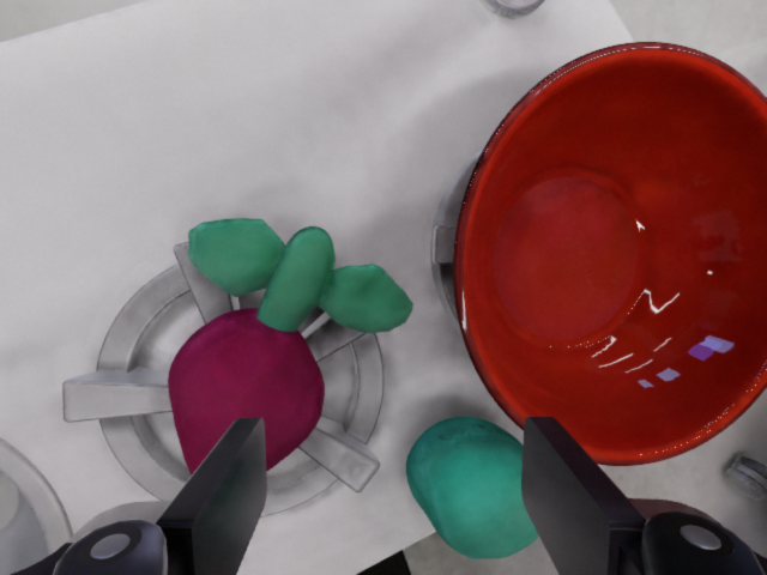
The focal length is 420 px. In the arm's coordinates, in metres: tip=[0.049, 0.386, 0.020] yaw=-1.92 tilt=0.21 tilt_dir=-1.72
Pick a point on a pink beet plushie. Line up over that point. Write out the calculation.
Pink beet plushie: pixel (222, 363)
Where the gripper would land: (343, 344)
Error right in the picture ≈ -0.049 m
Error up in the picture ≈ 0.009 m, ignoring height (the point only appears below the landing spot because of the viewpoint)
Picture right, in the arm's axes = (cos(yaw), sin(yaw)) = (cos(-1.92), sin(-1.92)) = (-0.342, -0.940)
Picture up, in the arm's axes = (-sin(yaw), cos(yaw)) = (0.940, -0.342)
Move = error right · picture right + error up · picture up = -0.049 · (-0.342, -0.940) + 0.009 · (0.940, -0.342) = (0.025, 0.043) m
Goal = tip + move = (0.049, 0.386) + (0.025, 0.043) = (0.074, 0.429) m
Length of the move = √(0.025² + 0.043²) = 0.050 m
Lined up before the move (within 0.02 m)? 0.050 ≥ 0.02, so no
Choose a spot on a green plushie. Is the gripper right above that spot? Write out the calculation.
Green plushie: pixel (456, 497)
Where the gripper would land: (343, 344)
Error right in the picture ≈ 0.042 m
Error up in the picture ≈ -0.058 m
Picture right, in the arm's axes = (cos(yaw), sin(yaw)) = (cos(-1.92), sin(-1.92)) = (-0.342, -0.940)
Picture up, in the arm's axes = (-sin(yaw), cos(yaw)) = (0.940, -0.342)
Move = error right · picture right + error up · picture up = 0.042 · (-0.342, -0.940) + (-0.058) · (0.940, -0.342) = (-0.069, -0.020) m
Goal = tip + move = (0.049, 0.386) + (-0.069, -0.020) = (-0.020, 0.366) m
Length of the move = √((-0.069)² + (-0.020)²) = 0.072 m
Lined up (within 0.02 m)? 0.072 ≥ 0.02, so no
